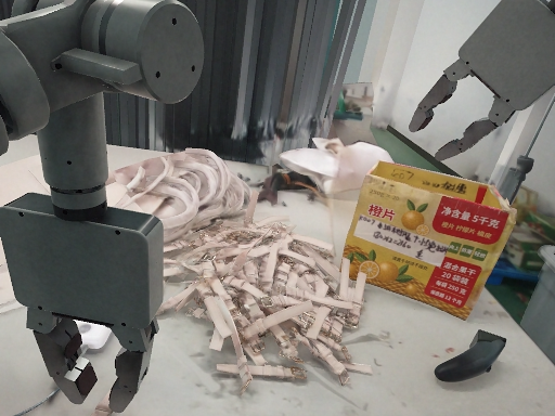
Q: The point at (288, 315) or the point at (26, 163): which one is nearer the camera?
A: point at (288, 315)
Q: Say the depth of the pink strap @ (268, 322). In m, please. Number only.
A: 0.634
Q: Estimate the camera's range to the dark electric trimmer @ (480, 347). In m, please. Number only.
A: 0.667
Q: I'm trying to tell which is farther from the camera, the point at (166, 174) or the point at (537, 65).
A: point at (166, 174)
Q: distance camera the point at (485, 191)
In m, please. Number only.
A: 0.896
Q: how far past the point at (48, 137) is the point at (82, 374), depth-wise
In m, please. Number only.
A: 0.167
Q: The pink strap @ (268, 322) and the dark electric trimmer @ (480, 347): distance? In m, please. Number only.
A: 0.406
